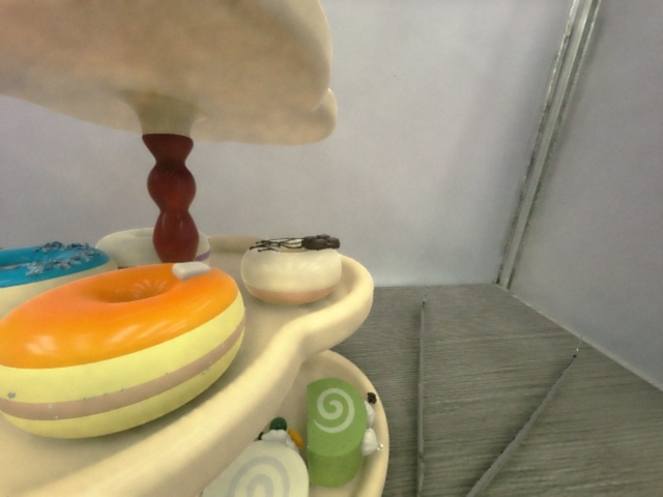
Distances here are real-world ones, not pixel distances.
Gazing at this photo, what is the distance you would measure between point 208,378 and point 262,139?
16.9cm

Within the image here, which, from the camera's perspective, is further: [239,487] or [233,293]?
[239,487]

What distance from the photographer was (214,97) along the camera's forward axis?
0.352 ft

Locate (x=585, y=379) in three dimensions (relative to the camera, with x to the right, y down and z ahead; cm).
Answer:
(27.9, 14.4, 25.5)

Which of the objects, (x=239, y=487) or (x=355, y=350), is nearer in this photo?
(x=239, y=487)

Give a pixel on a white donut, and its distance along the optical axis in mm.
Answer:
(299, 280), 132 mm

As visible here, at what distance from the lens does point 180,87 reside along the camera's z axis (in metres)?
0.098

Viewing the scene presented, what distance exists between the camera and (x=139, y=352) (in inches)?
2.39

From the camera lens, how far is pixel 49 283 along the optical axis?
102 mm

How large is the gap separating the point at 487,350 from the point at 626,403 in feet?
0.382

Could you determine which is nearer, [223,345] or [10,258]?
[223,345]

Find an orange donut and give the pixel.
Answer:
[82, 342]

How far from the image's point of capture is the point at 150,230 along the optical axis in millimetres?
185

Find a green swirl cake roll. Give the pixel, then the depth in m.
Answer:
(327, 439), 0.159 m

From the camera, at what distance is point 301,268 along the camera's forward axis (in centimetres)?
13.3

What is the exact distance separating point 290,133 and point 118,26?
10.4 cm

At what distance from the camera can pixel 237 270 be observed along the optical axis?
0.199 meters

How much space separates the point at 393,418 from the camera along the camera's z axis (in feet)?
0.695

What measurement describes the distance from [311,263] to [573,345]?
388 millimetres

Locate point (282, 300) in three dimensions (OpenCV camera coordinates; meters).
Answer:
(-0.029, 0.031, 0.136)
